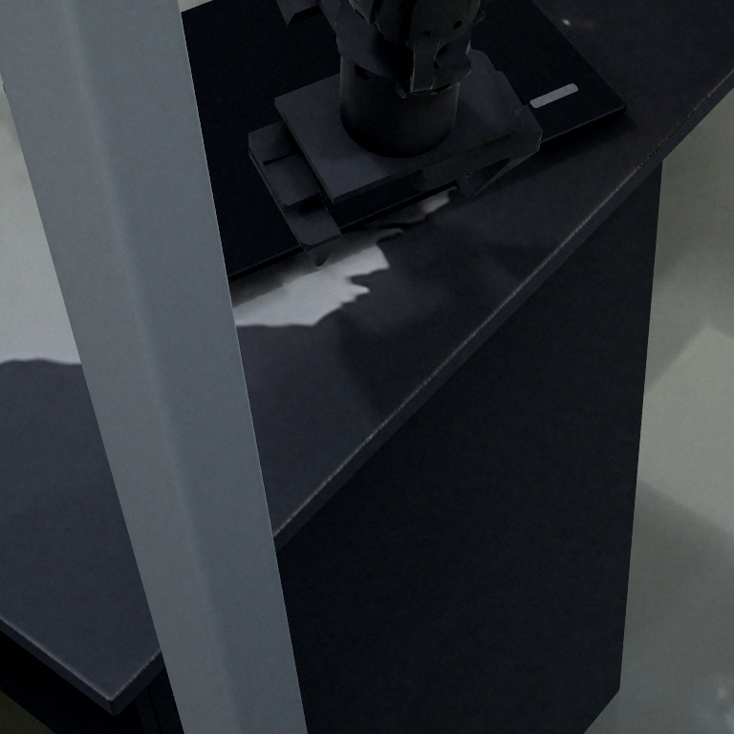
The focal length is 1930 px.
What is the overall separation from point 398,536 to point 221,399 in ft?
2.183

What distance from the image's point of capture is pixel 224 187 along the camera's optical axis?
1.082 metres

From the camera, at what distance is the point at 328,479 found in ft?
3.188

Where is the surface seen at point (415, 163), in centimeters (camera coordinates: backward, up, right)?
(-92.6, 9.8, 2.3)

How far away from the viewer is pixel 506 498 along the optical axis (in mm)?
1257

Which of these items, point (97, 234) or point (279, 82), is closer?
point (97, 234)

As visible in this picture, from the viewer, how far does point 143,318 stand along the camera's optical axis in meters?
0.444

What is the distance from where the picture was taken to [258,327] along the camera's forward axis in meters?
1.039

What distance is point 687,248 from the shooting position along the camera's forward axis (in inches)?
79.81

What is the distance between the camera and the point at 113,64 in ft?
1.281

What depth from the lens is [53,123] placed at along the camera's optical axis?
15.99 inches

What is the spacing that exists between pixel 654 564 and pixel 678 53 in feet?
2.419

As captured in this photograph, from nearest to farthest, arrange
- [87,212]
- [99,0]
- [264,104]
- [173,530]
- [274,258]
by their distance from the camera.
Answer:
[99,0] → [87,212] → [173,530] → [274,258] → [264,104]

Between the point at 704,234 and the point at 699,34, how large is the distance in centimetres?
89.5

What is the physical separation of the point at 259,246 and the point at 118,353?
594 millimetres

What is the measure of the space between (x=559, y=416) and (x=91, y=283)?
840 mm

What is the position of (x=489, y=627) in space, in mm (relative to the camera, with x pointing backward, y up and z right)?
(-1352, -183, 86)

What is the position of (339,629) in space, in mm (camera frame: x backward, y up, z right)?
(-1143, -156, -16)

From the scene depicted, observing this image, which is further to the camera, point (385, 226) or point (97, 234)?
point (385, 226)

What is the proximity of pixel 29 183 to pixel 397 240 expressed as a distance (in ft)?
0.726

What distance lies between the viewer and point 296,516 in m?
0.961

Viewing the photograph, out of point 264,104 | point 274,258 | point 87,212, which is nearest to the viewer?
point 87,212

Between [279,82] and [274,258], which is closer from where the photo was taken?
[274,258]
